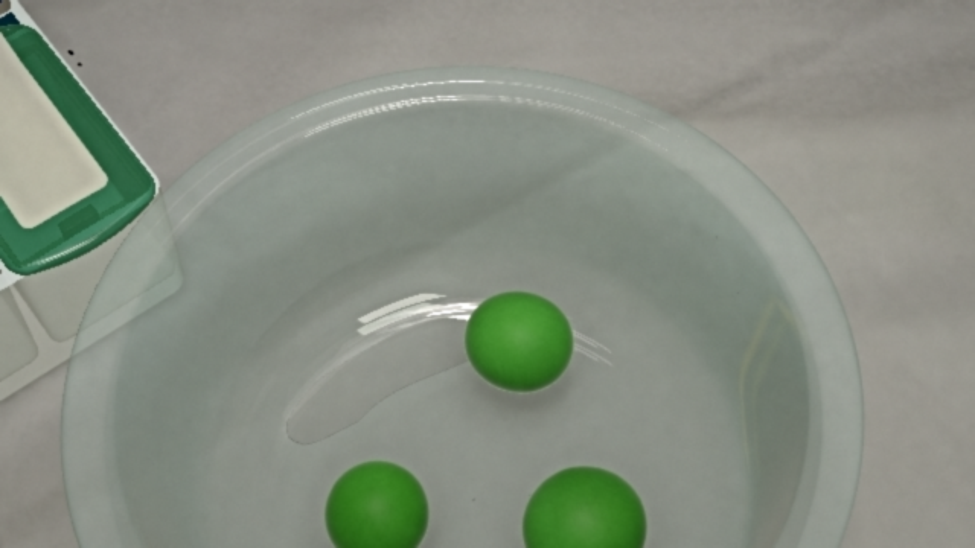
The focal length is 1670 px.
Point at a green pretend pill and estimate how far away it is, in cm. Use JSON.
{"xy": [380, 519], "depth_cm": 23.8}
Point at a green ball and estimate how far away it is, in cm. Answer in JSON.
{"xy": [538, 343], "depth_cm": 25.1}
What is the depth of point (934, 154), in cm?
28.7
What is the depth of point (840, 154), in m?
0.29
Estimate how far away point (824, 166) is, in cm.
28.6
